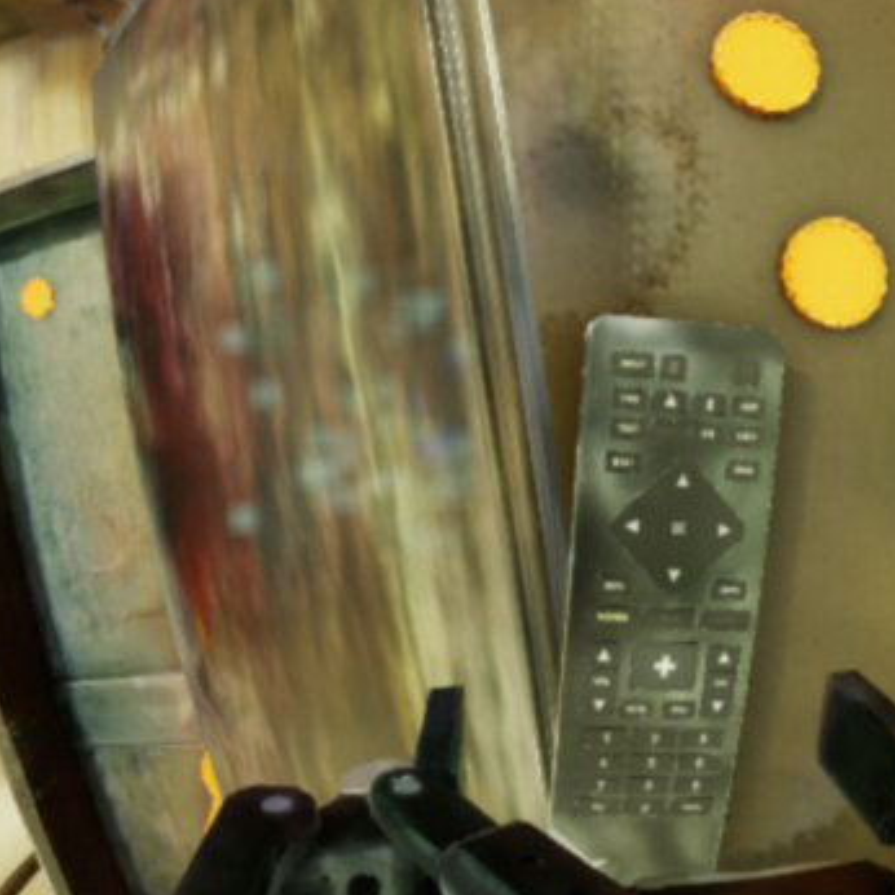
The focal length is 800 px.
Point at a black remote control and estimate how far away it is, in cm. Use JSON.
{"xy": [699, 430], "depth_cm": 19.8}
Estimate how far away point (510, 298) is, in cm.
22.2
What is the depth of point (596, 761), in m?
0.211
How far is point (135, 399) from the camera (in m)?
0.443
